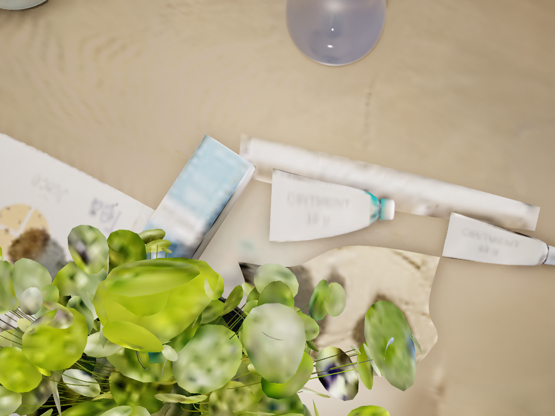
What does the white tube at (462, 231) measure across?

approximately 1.2 inches

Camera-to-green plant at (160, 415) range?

approximately 23.1 inches

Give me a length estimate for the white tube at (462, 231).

approximately 3.2 inches

